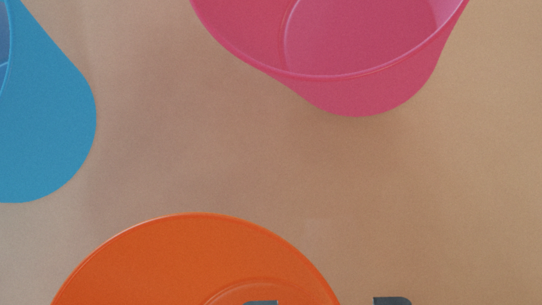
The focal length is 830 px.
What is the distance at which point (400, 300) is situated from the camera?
168mm

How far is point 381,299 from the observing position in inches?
6.65

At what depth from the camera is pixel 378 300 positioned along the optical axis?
169mm

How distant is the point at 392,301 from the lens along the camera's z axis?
0.551ft

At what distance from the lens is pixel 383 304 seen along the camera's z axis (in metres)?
0.167

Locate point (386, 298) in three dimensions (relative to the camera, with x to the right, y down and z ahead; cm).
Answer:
(2.4, 3.0, 16.9)

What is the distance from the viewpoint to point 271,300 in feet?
0.558

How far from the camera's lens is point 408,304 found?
16.7 centimetres

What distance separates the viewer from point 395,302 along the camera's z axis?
16.8cm

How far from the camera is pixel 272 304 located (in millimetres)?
169

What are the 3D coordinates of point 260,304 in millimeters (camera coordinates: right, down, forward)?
(-2, 31, 169)
